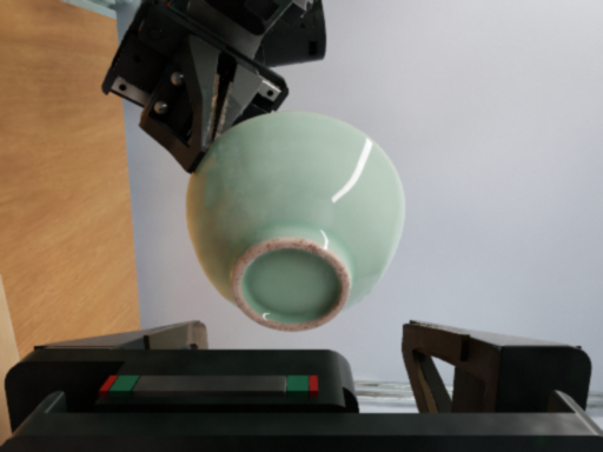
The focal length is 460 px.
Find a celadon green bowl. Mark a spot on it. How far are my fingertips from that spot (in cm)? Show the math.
Where the fingertips would meet: pixel (305, 337), depth ≈ 17.8 cm
Celadon green bowl: pixel (326, 241), depth ≈ 19.5 cm
Ahead = object depth - fingertip depth = 19.5 - 17.8 = 1.7 cm
Right of the fingertips ≈ 0.9 cm
Down from the fingertips ≈ -3.6 cm
Total distance = sqrt(ahead^2 + right^2 + down^2) = sqrt(1.7^2 + 0.9^2 + (-3.6)^2) = 4.1 cm
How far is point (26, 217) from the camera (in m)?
0.516
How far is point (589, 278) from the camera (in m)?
0.887
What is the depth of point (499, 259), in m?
0.883
